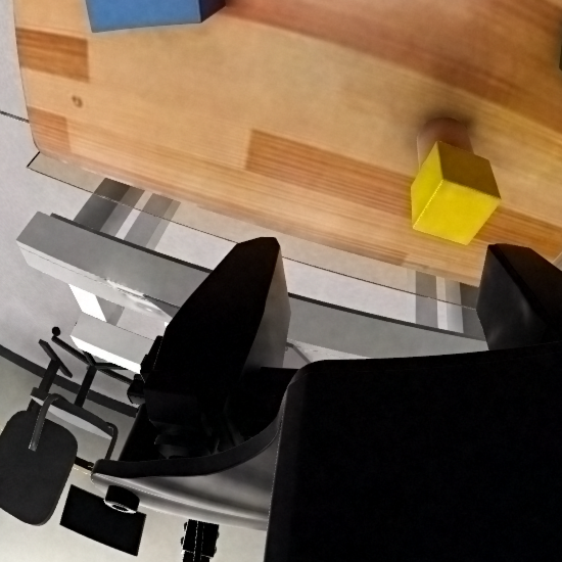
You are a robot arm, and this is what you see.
**Question:** What is the true 3D distance from the spot at pixel (548, 155) to the yellow block at pixel (458, 183)?
**Answer:** It comes to 9.0 cm.

**Question:** What depth would a depth sensor at the camera report for the spot at pixel (369, 95)?
**Answer:** Approximately 17.1 cm.

**Question:** how far away is the yellow block at pixel (458, 183) from the camera in this shot
**Answer:** It's roughly 13.4 cm from the lens.

**Question:** From this vantage point, how far off is the spot at pixel (518, 29)?
**Answer:** 12.4 cm or so.

**Question:** So how far away from us is the spot at pixel (228, 367) in this picture?
**Answer:** It's roughly 6.4 cm from the lens.

